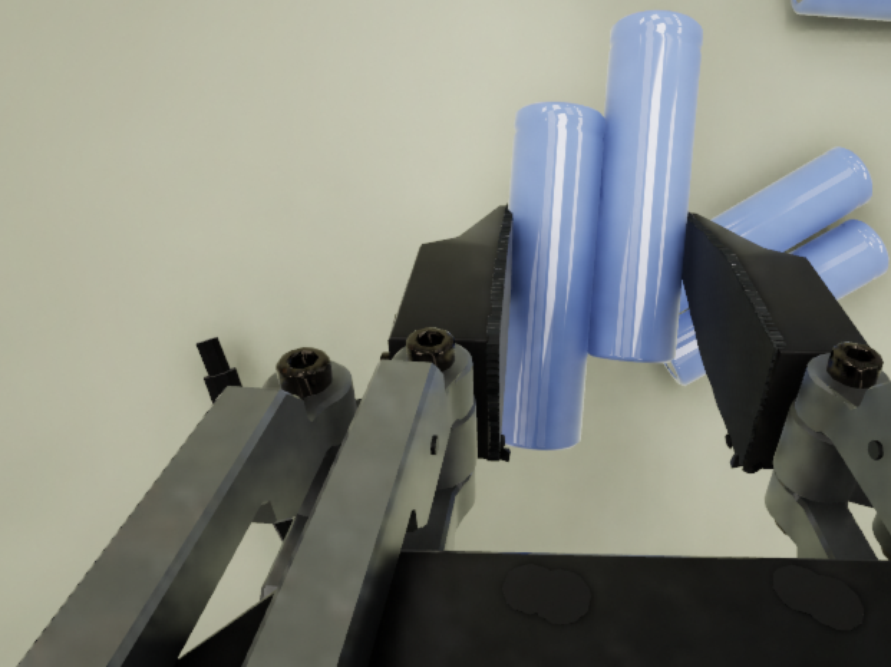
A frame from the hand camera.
Query: Which one's closer to my fingers, the spot at column 682, row 363 or the spot at column 838, row 214? Tell me briefly.
Result: Looks like the spot at column 682, row 363.
